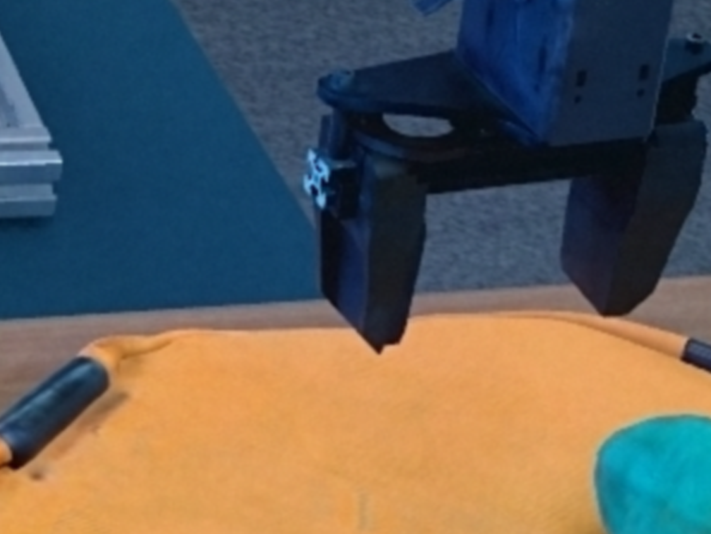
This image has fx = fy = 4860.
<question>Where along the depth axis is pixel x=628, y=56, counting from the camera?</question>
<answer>Looks like 1.06 m.</answer>
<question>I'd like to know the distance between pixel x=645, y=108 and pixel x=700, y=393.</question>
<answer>I get 0.30 m.</answer>
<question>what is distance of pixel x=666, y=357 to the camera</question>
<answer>It's roughly 1.38 m from the lens.</answer>
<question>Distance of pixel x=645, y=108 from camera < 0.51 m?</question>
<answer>no</answer>
